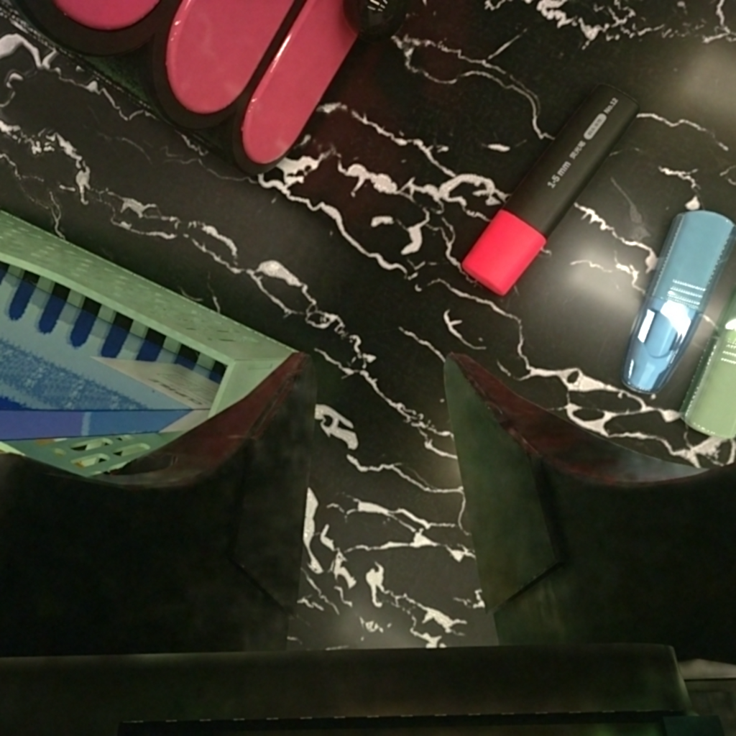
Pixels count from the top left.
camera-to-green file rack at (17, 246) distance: 26.5 cm
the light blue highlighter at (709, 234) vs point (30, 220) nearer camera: the light blue highlighter at (709, 234)
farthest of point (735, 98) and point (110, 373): point (735, 98)
